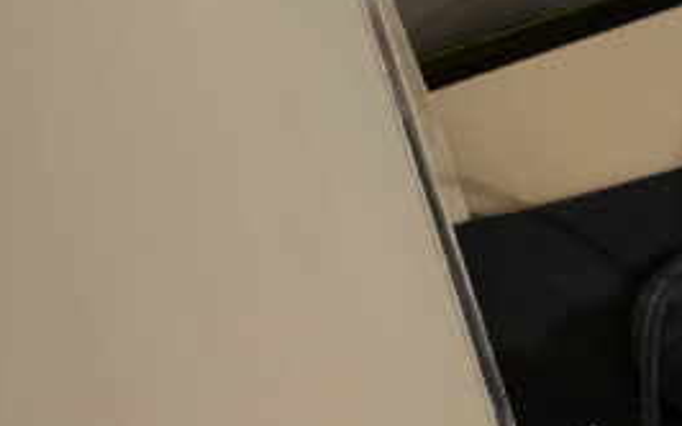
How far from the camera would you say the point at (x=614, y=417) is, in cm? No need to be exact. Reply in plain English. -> Roughly 125 centimeters.
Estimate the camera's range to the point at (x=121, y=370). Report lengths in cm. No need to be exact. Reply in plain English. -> 52 centimeters from the camera.
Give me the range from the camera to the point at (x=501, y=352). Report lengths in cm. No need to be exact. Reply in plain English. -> Estimated at 125 centimeters.
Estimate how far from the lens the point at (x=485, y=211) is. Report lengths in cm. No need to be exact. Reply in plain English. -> The point at (x=485, y=211) sits about 131 centimeters away.
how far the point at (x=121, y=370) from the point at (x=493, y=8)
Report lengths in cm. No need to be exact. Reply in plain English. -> Just about 159 centimeters.
